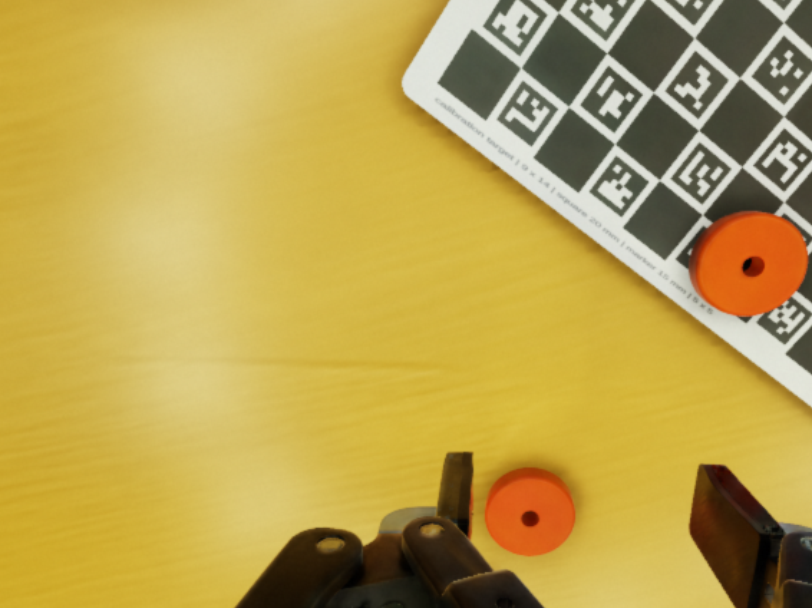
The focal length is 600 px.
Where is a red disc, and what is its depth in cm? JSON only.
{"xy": [543, 522], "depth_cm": 24.5}
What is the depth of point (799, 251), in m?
0.206
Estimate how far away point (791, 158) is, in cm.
20.7
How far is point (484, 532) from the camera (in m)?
0.257
